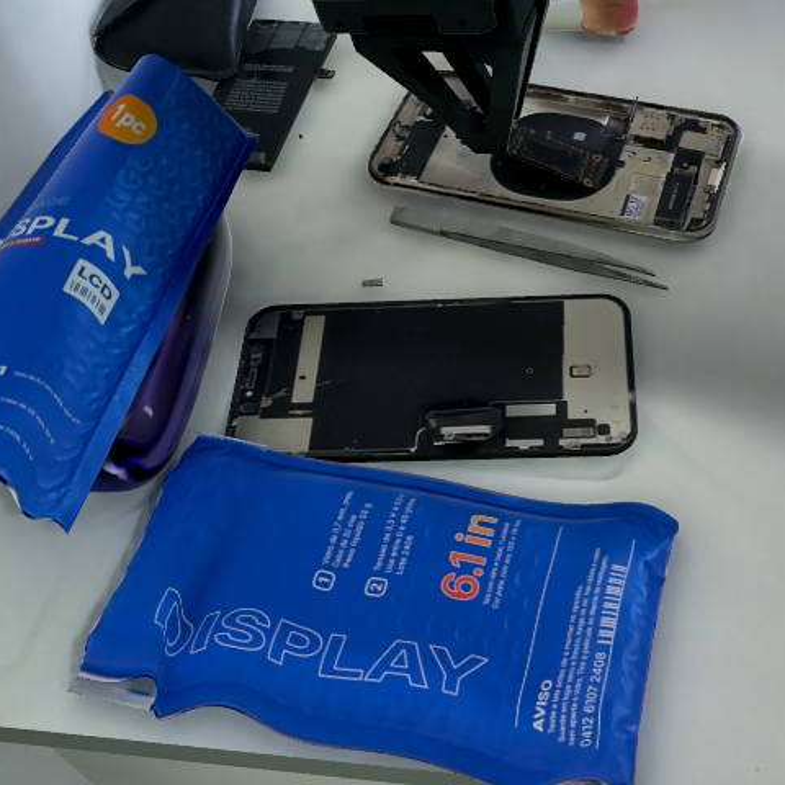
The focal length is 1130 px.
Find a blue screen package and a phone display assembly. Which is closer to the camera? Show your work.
Blue screen package: pixel (386, 653), depth ≈ 33.8 cm
Phone display assembly: pixel (545, 388), depth ≈ 41.3 cm
Depths: 33.8 < 41.3
Answer: blue screen package
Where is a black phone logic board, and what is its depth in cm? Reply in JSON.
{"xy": [525, 152], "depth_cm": 47.5}
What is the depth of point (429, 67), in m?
0.441
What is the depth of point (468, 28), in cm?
37.4
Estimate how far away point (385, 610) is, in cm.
34.7
